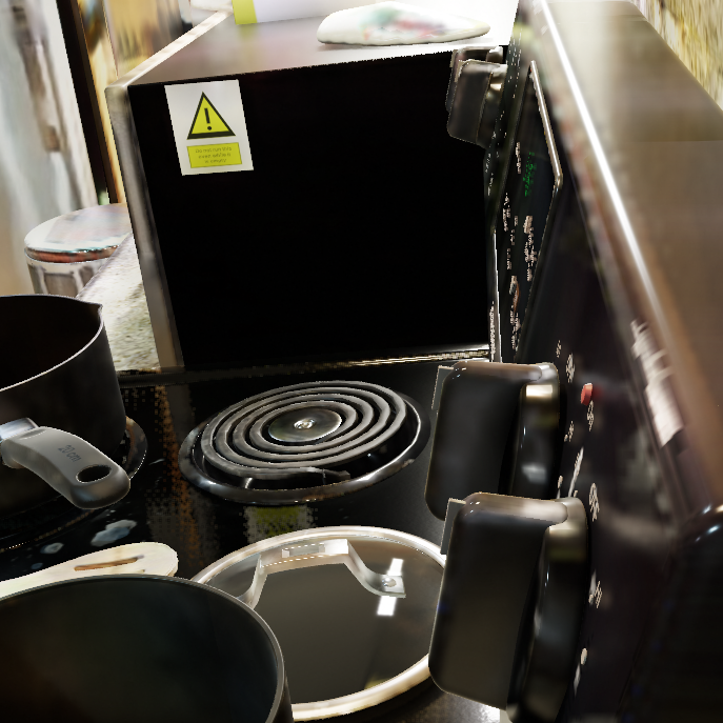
Q1. Tell me the distance from the viewpoint to the stove knob seen at (x=493, y=550).
A1. 0.287 metres

Q2. Tell me the distance from the viewpoint to the spot at pixel (x=358, y=441).
A2. 0.858 metres

Q3. Tell me the distance from the viewpoint to the spot at pixel (x=420, y=26).
A3. 1.011 metres

